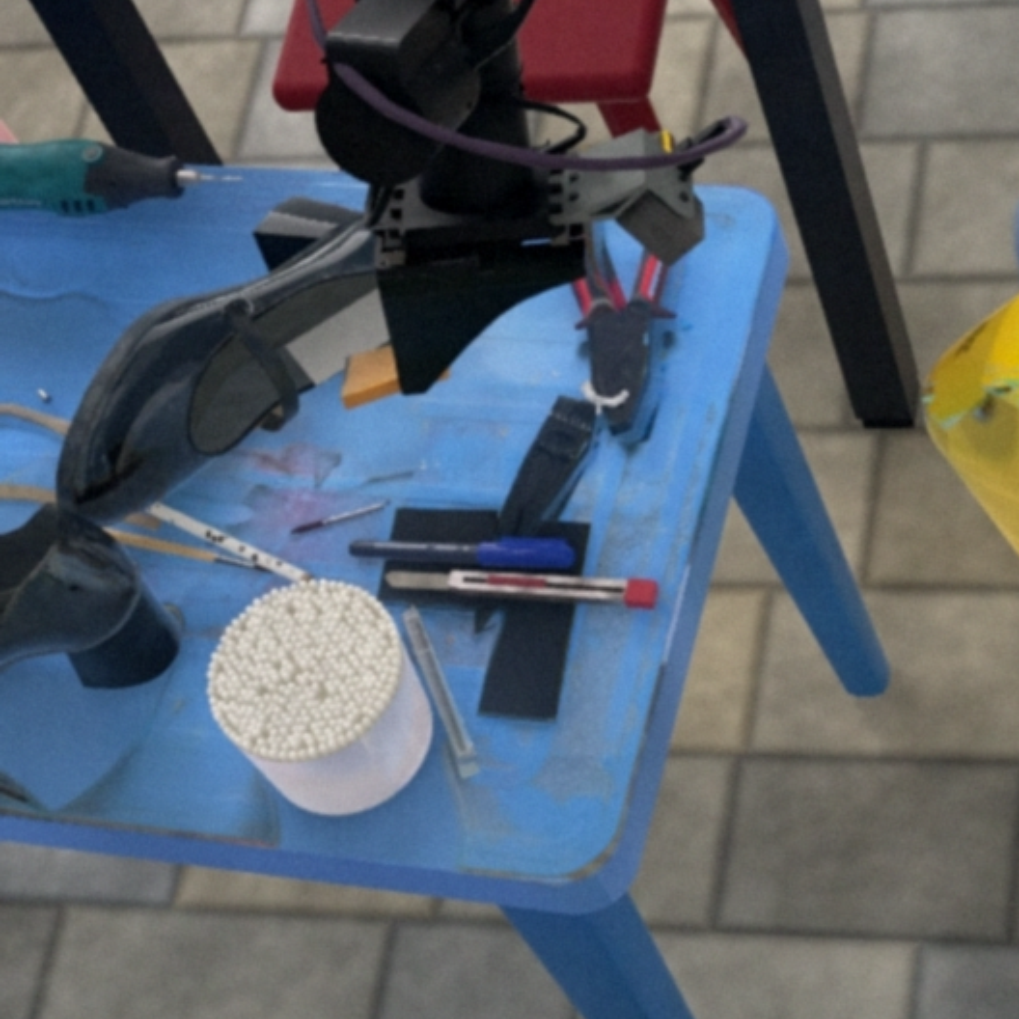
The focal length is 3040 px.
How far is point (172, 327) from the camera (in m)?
1.638
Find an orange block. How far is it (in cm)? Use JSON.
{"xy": [375, 365], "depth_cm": 152.8}
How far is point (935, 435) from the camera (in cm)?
199.4
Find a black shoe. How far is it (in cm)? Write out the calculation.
Pixel: (118, 466)
Opposite edges: (163, 301), (269, 432)
Span in pixels = √((269 − 163)² + (432 − 301)²) = 169 px
Physical span ≈ 9.2 cm
Depth = focal length × physical span / span in pixels = 3040 × 9.2 / 169 = 165.5 cm
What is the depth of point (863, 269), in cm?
206.6
